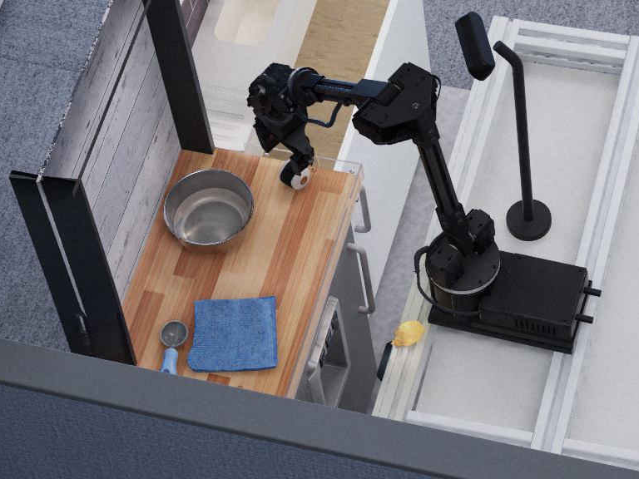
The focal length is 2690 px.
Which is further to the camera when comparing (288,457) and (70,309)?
(70,309)

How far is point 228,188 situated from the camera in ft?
11.723

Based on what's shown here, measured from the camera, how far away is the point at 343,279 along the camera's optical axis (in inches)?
145.28

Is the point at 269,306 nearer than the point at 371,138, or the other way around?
the point at 371,138

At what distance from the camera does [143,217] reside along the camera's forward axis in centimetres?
353.1

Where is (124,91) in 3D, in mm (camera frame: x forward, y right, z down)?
(3356, -243, -184)

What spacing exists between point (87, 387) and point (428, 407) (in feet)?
1.605

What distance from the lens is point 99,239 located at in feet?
10.570

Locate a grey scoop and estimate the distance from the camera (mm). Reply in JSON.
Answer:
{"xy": [171, 333], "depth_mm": 3479}

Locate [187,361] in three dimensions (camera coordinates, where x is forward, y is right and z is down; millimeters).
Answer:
(3453, -169, 156)

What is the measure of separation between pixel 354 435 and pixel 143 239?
56.6 centimetres

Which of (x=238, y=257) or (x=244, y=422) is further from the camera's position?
(x=238, y=257)

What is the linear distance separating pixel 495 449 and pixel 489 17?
1.450 meters

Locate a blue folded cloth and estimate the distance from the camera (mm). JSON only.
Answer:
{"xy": [250, 341], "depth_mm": 3458}

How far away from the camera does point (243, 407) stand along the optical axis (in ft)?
10.309

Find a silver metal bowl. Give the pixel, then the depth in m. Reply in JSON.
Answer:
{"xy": [227, 209], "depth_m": 3.576}

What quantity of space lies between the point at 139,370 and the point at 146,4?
0.439 m

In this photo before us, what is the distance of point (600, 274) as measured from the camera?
3470 mm

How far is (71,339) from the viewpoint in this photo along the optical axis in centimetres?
344.0

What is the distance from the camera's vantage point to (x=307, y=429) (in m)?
3.118
